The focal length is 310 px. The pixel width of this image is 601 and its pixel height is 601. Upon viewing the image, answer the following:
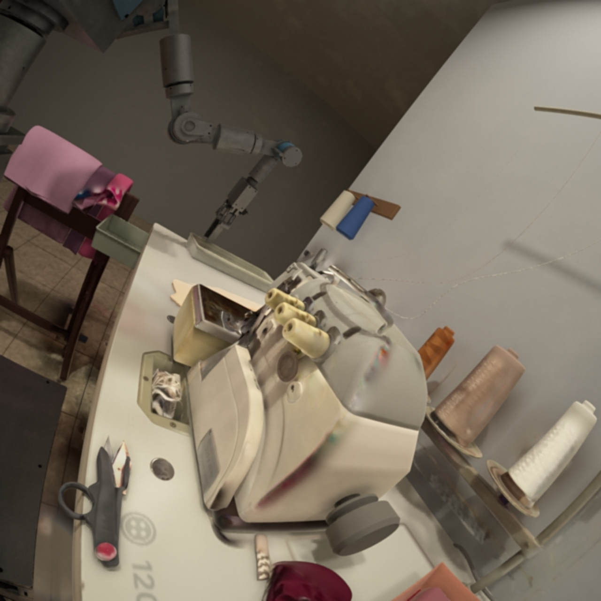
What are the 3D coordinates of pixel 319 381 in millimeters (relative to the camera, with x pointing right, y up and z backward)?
(15, -65, -246)

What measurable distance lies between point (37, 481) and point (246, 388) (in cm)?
58.0

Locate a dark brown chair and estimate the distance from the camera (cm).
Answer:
[75, 218], 83.4 cm

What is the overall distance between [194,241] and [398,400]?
0.806 meters

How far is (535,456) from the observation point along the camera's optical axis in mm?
291

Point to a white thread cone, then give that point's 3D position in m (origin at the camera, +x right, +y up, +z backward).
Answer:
(576, 428), at (0.350, -0.163, -0.263)

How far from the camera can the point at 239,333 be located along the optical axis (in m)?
0.383

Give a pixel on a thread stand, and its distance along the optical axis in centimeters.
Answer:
[460,465], 37.9 centimeters

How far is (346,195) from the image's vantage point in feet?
3.391

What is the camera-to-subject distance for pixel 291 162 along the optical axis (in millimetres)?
803

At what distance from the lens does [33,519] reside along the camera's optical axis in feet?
1.080

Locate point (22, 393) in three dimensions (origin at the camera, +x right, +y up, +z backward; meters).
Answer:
(-0.691, -0.230, -0.535)

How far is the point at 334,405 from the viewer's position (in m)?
0.221

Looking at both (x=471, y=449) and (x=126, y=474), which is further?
(x=471, y=449)

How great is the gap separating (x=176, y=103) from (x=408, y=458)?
0.781m

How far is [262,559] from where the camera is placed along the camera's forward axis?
0.682 feet

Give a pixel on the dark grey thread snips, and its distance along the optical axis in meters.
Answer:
[104, 547], 0.130 meters

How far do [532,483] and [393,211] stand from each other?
0.800 meters

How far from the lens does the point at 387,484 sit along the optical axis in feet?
0.917

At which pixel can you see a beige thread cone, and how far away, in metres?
(465, 414), 0.383 metres

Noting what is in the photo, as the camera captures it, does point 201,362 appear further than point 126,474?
Yes

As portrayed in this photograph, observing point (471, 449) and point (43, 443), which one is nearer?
point (471, 449)
